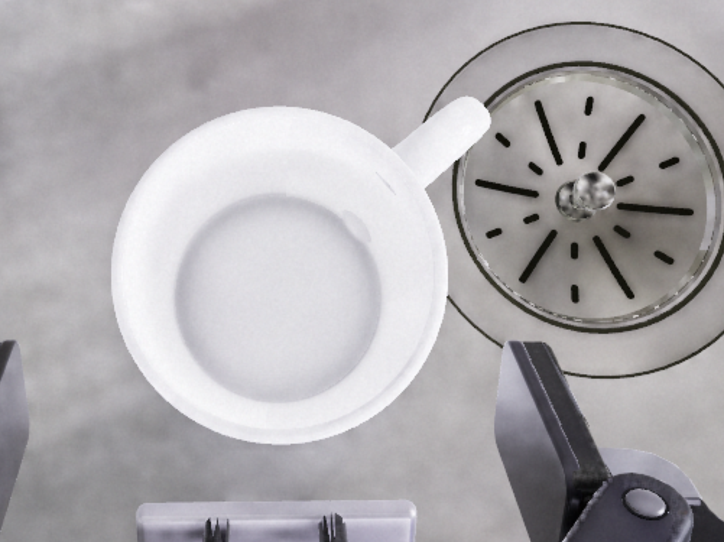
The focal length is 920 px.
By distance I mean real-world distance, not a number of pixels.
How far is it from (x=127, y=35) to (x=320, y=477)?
0.481 ft

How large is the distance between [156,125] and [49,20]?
0.048 m

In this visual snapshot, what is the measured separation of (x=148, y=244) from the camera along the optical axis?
212mm

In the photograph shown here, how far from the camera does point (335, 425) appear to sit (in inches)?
7.45

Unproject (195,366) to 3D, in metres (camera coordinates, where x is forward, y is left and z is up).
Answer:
(0.257, 0.047, -0.026)

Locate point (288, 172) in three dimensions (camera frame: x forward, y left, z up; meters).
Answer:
(0.244, 0.020, 0.026)

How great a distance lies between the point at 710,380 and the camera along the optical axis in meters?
0.287

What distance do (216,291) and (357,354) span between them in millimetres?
45

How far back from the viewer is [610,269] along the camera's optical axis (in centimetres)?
29.9

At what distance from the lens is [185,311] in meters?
0.267

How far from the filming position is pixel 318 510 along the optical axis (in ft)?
0.333

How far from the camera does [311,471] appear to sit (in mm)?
273

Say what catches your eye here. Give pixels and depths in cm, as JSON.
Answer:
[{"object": "white mug", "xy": [244, 271], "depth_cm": 27.0}]

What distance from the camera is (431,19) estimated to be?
0.290m

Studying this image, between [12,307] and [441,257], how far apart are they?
0.142 metres
